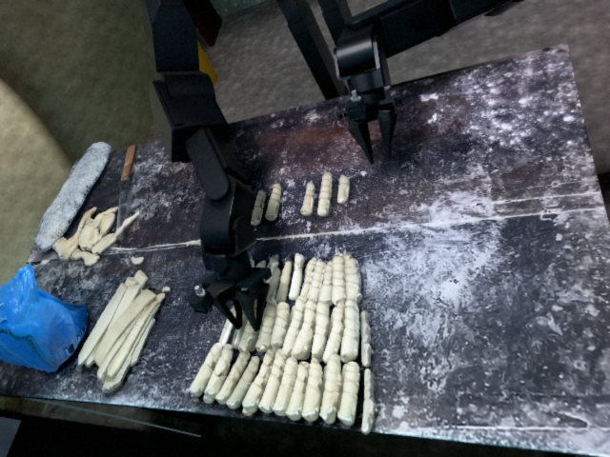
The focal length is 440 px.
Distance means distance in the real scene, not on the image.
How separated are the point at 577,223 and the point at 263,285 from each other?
491 mm

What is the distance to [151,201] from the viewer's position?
1.108 metres

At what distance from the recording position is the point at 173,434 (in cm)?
165.4

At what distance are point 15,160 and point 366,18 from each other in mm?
1993

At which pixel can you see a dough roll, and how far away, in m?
[250, 340], 0.738 m

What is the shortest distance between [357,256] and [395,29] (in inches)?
15.23

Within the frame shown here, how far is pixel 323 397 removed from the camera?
0.634 metres

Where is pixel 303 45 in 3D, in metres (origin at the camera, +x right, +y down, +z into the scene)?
(-0.004, -0.478, 1.140)

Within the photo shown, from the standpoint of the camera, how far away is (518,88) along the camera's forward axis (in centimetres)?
81.3

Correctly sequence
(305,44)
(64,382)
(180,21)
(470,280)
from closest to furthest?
(470,280) < (180,21) < (64,382) < (305,44)

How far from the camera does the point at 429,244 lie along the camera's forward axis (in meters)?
0.726

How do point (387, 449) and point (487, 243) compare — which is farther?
point (387, 449)

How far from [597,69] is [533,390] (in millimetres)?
1647

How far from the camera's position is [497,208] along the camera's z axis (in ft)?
2.323

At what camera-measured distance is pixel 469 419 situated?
1.881 feet

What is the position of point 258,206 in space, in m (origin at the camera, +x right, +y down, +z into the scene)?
(-0.097, -0.047, 0.915)

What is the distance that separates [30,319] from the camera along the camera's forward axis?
0.837 m

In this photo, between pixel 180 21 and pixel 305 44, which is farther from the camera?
pixel 305 44

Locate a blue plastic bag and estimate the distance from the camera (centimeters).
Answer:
(30,339), 83.5 centimeters

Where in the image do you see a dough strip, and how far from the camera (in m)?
(108, 341), 0.869 m
